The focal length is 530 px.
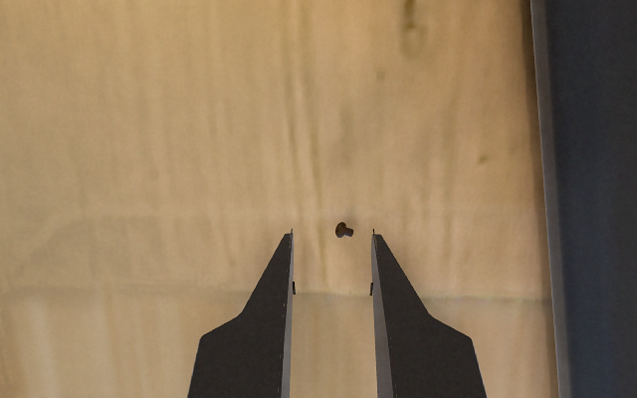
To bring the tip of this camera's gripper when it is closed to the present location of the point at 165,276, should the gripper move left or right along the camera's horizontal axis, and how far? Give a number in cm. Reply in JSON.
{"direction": "left", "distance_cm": 3.9}

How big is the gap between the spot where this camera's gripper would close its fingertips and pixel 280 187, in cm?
1.8

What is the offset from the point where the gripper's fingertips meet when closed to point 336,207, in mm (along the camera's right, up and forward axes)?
(2, 7, 10)

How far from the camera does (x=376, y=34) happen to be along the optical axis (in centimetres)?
11.0

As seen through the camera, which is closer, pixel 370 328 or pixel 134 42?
pixel 134 42

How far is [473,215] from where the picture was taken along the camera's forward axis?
0.12 metres

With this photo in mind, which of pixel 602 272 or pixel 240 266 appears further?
pixel 240 266

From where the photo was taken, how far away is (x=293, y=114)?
116 millimetres

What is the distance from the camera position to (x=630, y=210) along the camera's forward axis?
0.10 meters

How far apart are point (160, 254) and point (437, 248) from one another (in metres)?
0.07

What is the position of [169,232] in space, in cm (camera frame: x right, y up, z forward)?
(-3.5, -0.8, 12.4)

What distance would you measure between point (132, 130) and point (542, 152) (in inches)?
3.44

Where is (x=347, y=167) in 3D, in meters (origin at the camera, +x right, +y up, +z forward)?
(0.007, 0.007, 0.119)

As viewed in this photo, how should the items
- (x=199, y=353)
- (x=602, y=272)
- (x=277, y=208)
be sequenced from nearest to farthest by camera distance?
(x=199, y=353), (x=602, y=272), (x=277, y=208)

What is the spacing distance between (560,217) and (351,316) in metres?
0.06

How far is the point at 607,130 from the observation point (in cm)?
9.0

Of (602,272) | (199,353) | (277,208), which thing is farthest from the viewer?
(277,208)

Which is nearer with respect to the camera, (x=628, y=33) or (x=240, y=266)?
(x=628, y=33)

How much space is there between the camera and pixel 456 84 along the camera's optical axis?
0.372 feet

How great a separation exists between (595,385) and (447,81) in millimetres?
71

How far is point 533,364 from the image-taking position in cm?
13.5

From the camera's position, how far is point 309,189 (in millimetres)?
121

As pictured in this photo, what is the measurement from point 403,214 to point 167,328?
65 millimetres

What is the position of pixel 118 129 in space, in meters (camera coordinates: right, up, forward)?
(-0.044, 0.015, 0.117)

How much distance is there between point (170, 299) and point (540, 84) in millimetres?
96

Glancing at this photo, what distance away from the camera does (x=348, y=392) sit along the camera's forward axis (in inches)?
5.43

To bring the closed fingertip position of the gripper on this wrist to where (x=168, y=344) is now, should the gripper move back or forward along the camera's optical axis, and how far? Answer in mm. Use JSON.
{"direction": "forward", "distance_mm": 21}
